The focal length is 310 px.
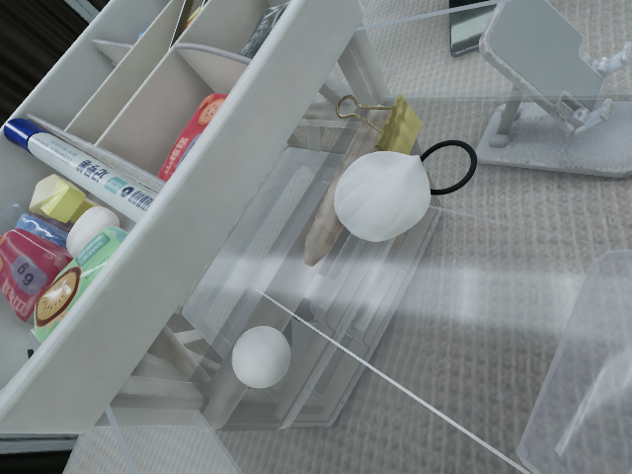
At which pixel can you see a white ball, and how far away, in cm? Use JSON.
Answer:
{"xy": [255, 361], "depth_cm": 11.8}

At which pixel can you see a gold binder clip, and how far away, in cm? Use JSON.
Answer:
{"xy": [408, 121], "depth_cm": 15.4}

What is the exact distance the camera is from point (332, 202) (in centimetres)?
14.6

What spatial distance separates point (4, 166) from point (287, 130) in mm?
175

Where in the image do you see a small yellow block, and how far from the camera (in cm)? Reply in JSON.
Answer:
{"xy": [62, 206], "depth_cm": 15.1}

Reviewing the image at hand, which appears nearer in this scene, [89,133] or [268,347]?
[268,347]

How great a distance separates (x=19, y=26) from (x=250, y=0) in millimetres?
950

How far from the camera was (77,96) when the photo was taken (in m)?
0.189

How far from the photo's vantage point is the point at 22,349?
0.390 feet

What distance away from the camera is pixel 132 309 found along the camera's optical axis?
10.3cm

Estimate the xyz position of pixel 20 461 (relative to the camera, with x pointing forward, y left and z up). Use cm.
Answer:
(53.8, 52.1, -39.6)

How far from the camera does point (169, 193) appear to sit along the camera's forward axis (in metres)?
0.101

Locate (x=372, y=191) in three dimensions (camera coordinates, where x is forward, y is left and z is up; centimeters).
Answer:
(12.0, -2.2, 1.8)

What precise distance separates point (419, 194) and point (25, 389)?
0.468 feet

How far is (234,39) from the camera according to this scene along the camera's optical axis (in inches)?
6.11

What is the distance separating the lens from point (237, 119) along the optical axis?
11.0 centimetres

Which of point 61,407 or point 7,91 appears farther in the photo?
point 7,91

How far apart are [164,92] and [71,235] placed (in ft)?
0.271

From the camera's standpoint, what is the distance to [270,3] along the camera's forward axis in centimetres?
16.2

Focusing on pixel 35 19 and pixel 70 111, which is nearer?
pixel 70 111
